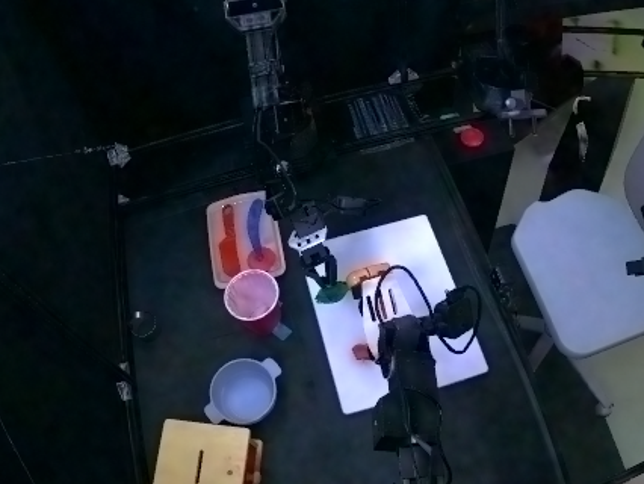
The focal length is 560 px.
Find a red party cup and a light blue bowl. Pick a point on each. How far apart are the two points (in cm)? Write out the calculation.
Red party cup: pixel (251, 289), depth ≈ 105.8 cm
Light blue bowl: pixel (236, 398), depth ≈ 100.4 cm
Offset in the image plane ≈ 20.0 cm
Depth offset = 105.8 − 100.4 = 5.4 cm
Straight-line distance = √(offset in the image plane² + depth offset²) = √(20.0² + 5.4²) = 20.7 cm
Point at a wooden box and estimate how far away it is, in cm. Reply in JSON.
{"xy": [226, 480], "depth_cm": 82.5}
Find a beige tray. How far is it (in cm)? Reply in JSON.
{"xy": [266, 227], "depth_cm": 119.2}
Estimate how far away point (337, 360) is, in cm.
102.0
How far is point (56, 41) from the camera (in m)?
1.012
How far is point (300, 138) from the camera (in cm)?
118.5
